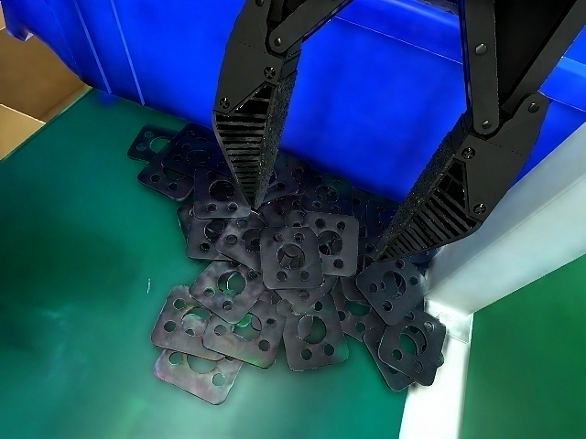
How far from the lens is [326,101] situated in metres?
0.315

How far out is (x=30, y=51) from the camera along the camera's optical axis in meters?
1.012

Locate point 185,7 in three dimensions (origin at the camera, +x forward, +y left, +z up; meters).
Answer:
(0.291, 0.088, 0.172)

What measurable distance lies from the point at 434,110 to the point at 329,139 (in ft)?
0.327

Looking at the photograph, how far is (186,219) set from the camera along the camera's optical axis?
0.332 m

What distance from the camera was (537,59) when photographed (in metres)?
0.116

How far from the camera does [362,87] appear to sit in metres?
0.292

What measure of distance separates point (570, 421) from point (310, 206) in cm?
28.6

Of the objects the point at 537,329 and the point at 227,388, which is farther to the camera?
the point at 537,329

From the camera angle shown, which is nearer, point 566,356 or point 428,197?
point 428,197

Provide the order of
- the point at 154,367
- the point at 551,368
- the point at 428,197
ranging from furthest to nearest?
1. the point at 551,368
2. the point at 154,367
3. the point at 428,197

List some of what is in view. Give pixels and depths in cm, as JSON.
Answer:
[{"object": "dark grey face plate", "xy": [266, 313], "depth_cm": 29.6}]

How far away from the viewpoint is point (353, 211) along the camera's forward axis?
14.21 inches

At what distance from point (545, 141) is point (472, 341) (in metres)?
0.180

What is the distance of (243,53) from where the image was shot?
0.138m

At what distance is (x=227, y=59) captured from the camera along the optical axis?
0.462 ft

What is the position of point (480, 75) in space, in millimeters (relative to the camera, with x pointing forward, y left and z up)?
(119, -62, 48)

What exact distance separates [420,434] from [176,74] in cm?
38.1
